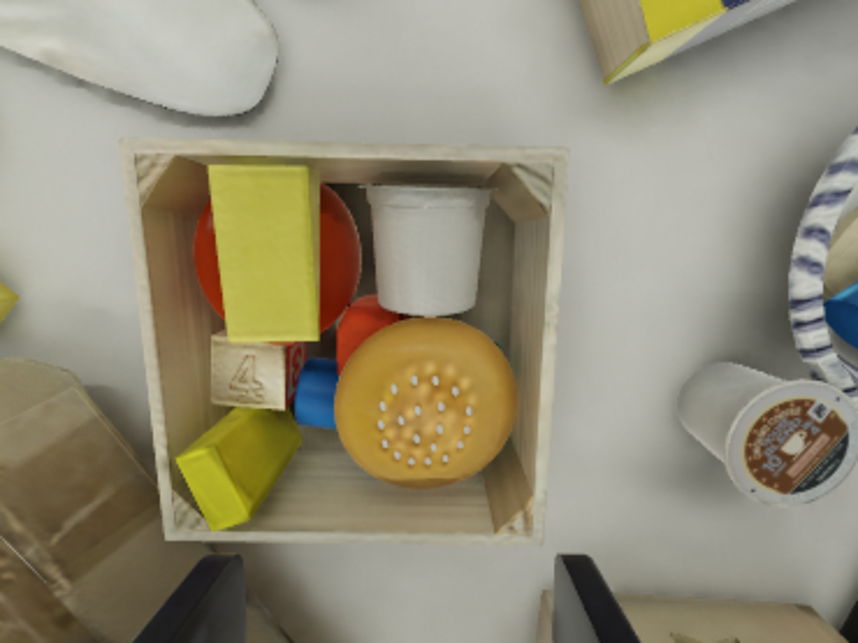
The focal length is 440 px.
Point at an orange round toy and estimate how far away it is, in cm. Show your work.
Position in the image: (446, 379)
Edges: (333, 402), (517, 402)
Apparent size = 517 - 333 = 184 px
True size ~ 6.8 cm
Distance = focal length * true size / apparent size = 440 * 6.8 / 184 = 16.3 cm
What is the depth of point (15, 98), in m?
0.18
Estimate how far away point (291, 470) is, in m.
0.19
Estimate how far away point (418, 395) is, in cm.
15.2
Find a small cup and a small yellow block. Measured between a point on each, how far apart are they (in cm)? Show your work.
Small cup: pixel (745, 405), depth ~ 15.9 cm
Small yellow block: pixel (219, 460), depth ~ 14.5 cm
Gap in the image plane ~ 18.5 cm
Depth gap = 15.9 - 14.5 = 1.4 cm
Straight-line distance = sqrt(gap in the image plane**2 + depth gap**2) = sqrt(18.5**2 + 1.4**2) = 18.6 cm
